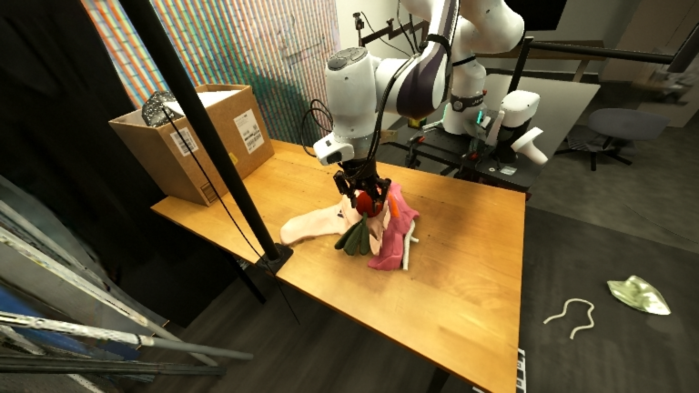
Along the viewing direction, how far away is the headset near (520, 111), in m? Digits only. 0.737
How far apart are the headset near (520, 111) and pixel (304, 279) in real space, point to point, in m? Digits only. 0.814
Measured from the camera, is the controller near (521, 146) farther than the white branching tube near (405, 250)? yes
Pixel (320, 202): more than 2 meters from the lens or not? no
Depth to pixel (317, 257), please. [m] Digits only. 0.662
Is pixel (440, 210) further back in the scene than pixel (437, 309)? yes
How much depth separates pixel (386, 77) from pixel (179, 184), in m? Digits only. 0.429
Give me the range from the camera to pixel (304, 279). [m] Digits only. 0.615
